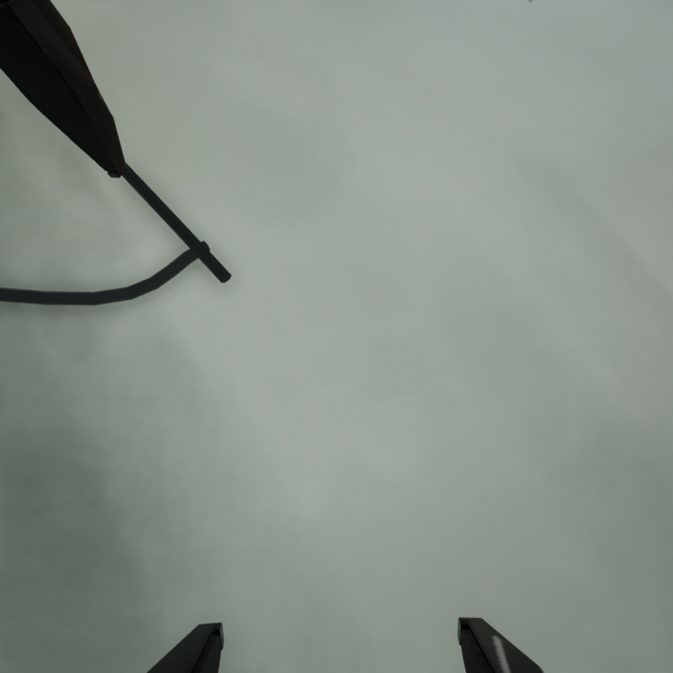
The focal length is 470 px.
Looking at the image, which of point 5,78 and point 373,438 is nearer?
point 373,438

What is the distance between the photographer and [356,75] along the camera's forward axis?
0.28 m

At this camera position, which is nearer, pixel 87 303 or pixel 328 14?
pixel 87 303

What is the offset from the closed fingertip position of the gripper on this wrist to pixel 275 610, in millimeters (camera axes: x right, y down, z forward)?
(-23, 35, 69)

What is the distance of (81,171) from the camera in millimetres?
226

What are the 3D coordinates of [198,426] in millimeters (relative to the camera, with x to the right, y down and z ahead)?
(-55, 36, 187)

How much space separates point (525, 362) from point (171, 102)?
0.23m

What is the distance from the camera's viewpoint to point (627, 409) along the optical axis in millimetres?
218

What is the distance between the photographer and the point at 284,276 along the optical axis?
220 mm

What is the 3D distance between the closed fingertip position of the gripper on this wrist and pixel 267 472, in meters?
0.09

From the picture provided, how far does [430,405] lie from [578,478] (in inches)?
2.76

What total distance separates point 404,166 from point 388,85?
0.06m

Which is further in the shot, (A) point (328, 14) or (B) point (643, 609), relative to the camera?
(A) point (328, 14)

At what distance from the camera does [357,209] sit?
0.24 meters

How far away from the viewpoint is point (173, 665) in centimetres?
8.0

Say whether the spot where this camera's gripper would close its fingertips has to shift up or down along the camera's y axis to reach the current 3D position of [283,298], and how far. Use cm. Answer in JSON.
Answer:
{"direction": "up", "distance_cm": 7.9}

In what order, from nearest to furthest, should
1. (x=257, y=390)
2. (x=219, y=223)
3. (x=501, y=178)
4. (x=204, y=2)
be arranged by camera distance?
(x=257, y=390) → (x=219, y=223) → (x=501, y=178) → (x=204, y=2)

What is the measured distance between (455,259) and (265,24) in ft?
0.62

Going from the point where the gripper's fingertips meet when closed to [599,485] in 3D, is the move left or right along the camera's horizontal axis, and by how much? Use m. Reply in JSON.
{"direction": "right", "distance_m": 0.111}

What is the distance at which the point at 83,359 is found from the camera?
19.1 centimetres

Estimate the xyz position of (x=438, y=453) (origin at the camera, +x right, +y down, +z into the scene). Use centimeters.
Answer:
(4.2, 4.9, 19.7)

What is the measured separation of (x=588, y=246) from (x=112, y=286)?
0.24 meters

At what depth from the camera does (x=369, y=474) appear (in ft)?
0.62

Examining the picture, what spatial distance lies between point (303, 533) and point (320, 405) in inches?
1.95

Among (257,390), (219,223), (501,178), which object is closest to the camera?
(257,390)

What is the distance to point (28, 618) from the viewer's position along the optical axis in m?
0.15

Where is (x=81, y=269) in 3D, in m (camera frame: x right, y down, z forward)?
(-0.111, -0.029, 0.206)
